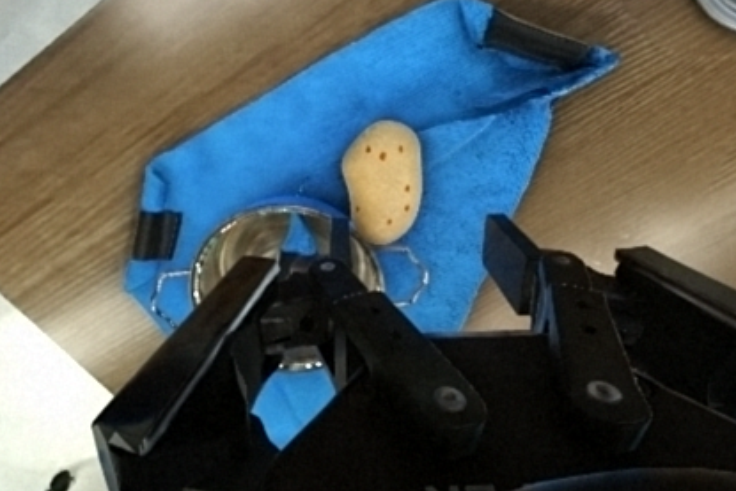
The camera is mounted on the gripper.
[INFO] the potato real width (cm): 3.5
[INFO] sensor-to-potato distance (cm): 19.6
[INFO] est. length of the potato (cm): 5.9
